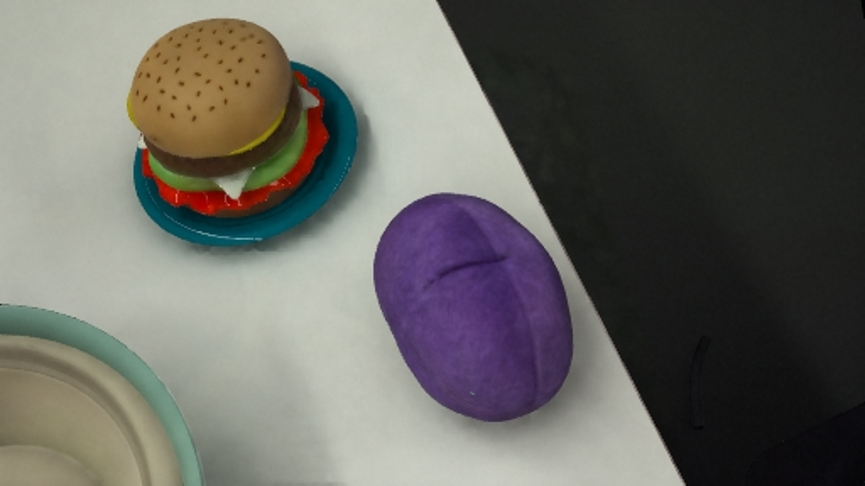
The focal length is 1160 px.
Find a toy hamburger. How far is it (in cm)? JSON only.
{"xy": [206, 129], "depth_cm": 44.5}
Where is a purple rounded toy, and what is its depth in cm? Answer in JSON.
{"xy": [456, 257], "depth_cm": 39.9}
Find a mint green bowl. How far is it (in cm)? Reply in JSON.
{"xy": [90, 341], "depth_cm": 37.7}
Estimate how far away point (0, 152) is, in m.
0.532
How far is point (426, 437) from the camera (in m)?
0.439
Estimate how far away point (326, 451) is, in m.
0.440
